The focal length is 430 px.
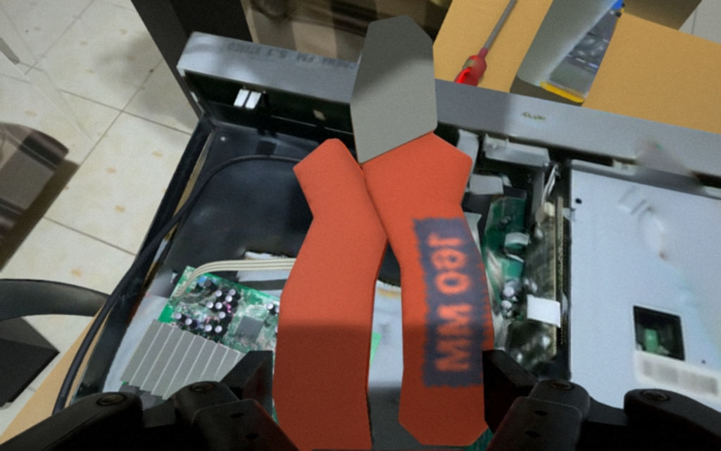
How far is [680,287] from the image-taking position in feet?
0.804

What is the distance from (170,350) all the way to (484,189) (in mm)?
220

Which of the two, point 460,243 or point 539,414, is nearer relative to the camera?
point 539,414

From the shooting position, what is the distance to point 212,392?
3.85 inches

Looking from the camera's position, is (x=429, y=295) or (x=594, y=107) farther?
(x=594, y=107)

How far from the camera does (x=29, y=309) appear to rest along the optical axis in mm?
288

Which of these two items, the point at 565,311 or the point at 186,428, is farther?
the point at 565,311

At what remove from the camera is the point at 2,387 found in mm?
692

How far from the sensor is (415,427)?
5.39 inches

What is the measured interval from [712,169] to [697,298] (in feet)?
0.261

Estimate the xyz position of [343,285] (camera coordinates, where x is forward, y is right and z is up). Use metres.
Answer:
(0.144, -0.006, -0.020)

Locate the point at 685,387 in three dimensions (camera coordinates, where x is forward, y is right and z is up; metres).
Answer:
(0.223, 0.170, -0.085)

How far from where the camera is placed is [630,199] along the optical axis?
26.9cm

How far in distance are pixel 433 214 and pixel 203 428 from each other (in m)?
0.100

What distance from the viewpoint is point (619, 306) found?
24.1 cm

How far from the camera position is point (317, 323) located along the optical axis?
0.463 ft

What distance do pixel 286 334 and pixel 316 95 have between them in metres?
0.186
